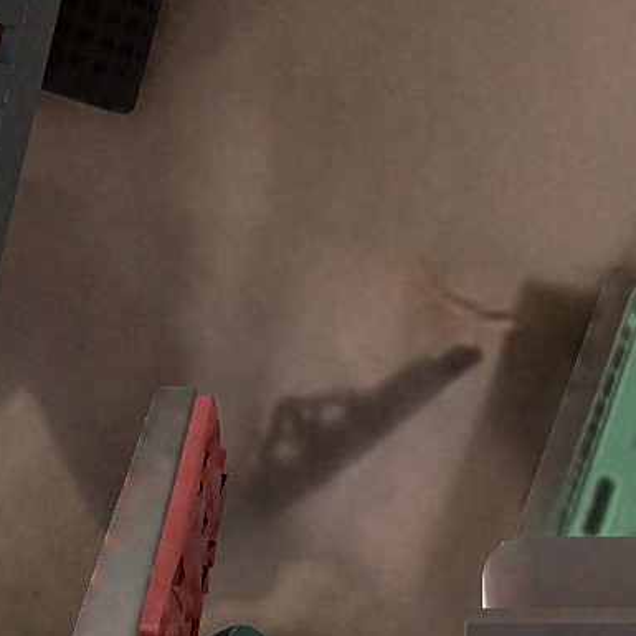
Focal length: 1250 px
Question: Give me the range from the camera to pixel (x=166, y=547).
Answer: 5.6 inches

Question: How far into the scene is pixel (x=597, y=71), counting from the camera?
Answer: 38.4 inches

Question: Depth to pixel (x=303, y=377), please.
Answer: 40.7 inches

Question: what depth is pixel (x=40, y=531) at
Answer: 42.6 inches

